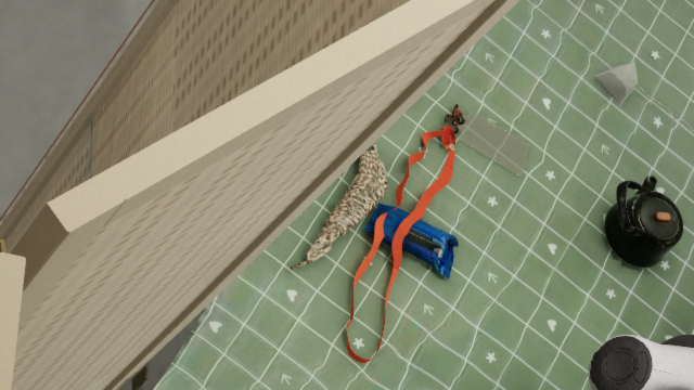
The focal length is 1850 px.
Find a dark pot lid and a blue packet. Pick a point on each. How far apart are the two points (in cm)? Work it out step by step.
Dark pot lid: pixel (663, 220), depth ≈ 233.2 cm
Blue packet: pixel (420, 241), depth ≈ 221.0 cm
Difference in the image plane ≈ 31.2 cm
Depth difference = 233.2 - 221.0 = 12.2 cm
Total distance = sqrt(difference in the image plane^2 + depth difference^2) = sqrt(31.2^2 + 12.2^2) = 33.5 cm
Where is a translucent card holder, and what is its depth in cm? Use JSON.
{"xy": [513, 155], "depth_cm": 235.5}
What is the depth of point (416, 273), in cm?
221.8
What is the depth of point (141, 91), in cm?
205.0
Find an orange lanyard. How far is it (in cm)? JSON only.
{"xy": [413, 217], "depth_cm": 221.7}
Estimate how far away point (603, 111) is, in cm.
246.0
